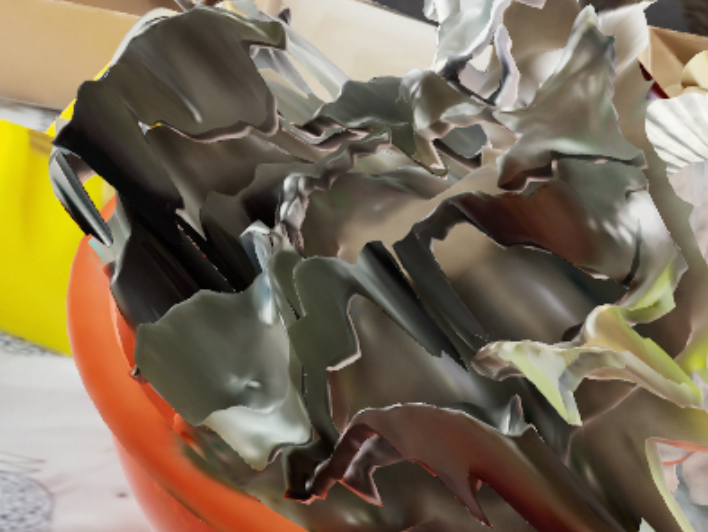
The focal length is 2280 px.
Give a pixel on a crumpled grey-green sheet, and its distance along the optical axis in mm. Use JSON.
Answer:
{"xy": [212, 336], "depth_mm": 801}

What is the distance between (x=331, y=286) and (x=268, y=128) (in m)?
0.091

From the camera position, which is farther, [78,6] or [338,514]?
[78,6]

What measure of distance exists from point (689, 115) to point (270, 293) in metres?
0.242

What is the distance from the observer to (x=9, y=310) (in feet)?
3.452

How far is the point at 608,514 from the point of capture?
0.727 m

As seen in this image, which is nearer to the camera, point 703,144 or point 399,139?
point 399,139

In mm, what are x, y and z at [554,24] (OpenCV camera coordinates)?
(83, -100, 937)

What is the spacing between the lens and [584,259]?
2.434ft

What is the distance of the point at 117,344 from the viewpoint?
2.736 ft

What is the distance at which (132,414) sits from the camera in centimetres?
79.4

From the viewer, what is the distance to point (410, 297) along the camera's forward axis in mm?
751

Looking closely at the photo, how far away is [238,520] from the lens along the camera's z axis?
74.9 cm

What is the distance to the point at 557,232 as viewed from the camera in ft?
2.441

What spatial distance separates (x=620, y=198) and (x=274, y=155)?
0.502 feet

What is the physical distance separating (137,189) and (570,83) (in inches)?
6.45

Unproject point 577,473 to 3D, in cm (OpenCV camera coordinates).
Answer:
(7.3, 6.7, 73.9)

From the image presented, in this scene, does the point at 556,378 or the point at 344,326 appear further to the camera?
the point at 344,326
